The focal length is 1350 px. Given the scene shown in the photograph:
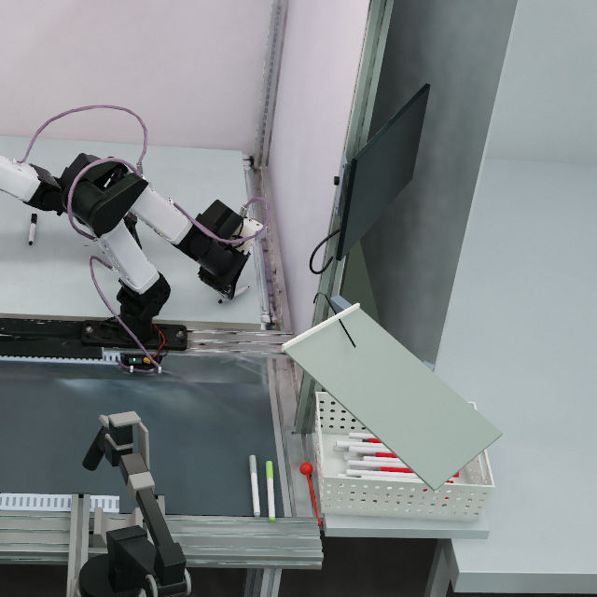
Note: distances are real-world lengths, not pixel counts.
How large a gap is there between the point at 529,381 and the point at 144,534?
1.023m

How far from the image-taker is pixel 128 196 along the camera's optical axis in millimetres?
2323

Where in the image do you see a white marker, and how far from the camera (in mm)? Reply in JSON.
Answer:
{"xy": [256, 489], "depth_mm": 2276}

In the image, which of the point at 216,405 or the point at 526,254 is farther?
the point at 526,254

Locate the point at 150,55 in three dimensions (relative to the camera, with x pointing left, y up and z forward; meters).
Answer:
(0.341, 0.560, 3.122)

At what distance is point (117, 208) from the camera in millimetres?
2319

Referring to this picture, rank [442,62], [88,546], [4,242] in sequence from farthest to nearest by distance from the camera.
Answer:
[4,242]
[442,62]
[88,546]

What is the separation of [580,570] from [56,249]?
1.262m

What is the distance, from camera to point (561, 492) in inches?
94.41

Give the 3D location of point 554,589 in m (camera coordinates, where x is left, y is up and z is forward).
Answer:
(-0.426, -0.484, 2.256)

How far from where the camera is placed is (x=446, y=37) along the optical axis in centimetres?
241.4

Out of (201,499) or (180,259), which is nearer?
(201,499)

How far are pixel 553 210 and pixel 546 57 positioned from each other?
1.214 ft

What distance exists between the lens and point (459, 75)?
2.315 metres

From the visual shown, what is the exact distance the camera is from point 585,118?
3.353 meters

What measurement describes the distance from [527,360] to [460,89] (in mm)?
653

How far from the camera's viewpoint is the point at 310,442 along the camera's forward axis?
7.905 feet

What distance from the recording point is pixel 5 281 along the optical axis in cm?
271.4
